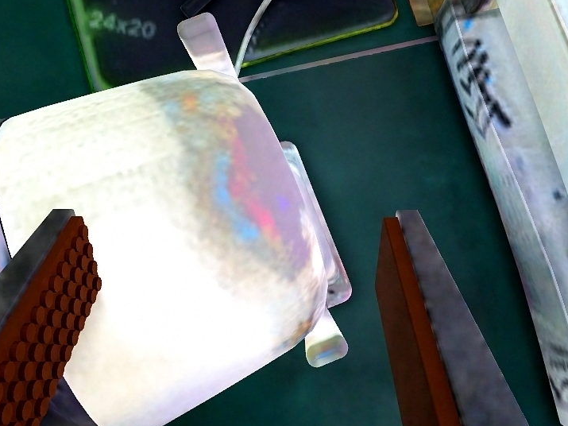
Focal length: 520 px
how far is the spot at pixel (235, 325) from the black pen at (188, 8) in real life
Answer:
0.234 m
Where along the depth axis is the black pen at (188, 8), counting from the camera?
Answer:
0.312 m
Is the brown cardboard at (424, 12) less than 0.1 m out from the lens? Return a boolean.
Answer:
False
